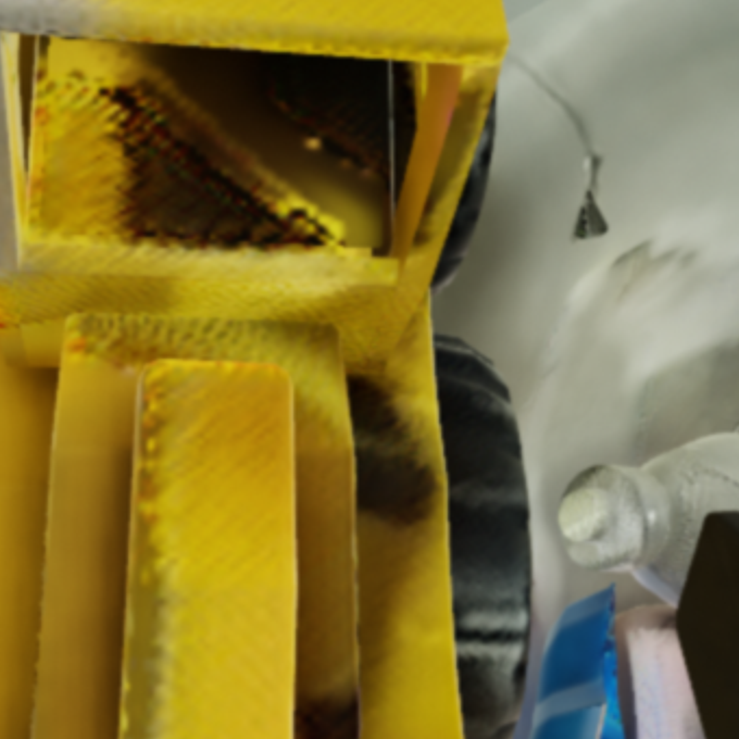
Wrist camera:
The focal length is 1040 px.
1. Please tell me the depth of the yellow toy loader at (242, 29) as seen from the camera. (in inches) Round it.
about 3 in
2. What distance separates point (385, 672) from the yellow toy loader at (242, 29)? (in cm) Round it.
about 6 cm
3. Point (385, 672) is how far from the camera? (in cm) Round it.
about 10 cm
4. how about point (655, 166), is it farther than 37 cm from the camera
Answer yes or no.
no
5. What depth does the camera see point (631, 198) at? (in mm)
about 262 mm
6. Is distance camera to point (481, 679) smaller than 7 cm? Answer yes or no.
no
